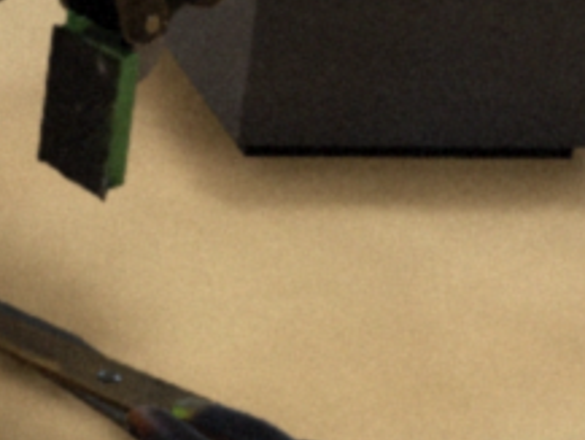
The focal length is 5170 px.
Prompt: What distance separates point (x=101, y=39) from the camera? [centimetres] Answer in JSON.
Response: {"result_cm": 123}

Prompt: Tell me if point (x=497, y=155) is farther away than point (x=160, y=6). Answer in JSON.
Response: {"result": true}

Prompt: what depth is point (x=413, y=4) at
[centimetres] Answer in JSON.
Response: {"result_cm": 155}

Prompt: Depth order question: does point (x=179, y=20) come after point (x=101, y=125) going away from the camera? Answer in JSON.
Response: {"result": true}

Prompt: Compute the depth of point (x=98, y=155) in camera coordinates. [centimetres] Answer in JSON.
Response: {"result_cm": 123}

